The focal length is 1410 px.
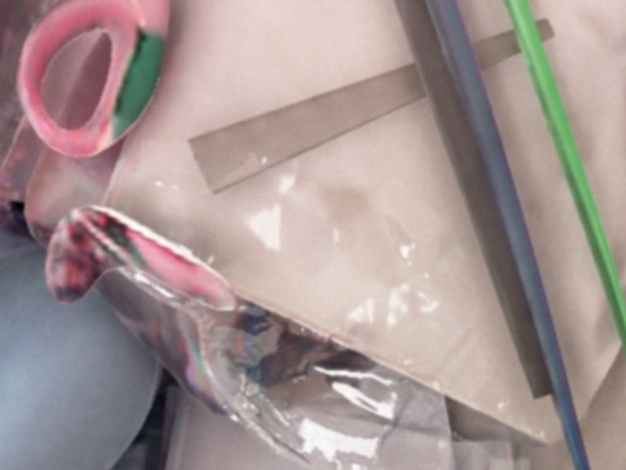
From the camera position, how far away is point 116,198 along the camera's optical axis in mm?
258

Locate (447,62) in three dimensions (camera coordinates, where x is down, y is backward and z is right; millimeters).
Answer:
(-32, -264, 25)

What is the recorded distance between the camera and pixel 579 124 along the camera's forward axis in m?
0.274

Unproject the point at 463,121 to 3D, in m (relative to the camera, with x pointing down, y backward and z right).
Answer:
(-0.021, -0.263, 0.028)

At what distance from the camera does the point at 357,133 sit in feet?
0.866

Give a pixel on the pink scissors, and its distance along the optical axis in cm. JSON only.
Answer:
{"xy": [136, 66], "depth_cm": 25.6}

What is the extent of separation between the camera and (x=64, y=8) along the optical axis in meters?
0.254

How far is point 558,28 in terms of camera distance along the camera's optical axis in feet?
0.898

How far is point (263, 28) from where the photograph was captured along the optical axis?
0.869ft

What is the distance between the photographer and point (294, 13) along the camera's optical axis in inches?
10.47

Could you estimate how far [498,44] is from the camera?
27.0cm
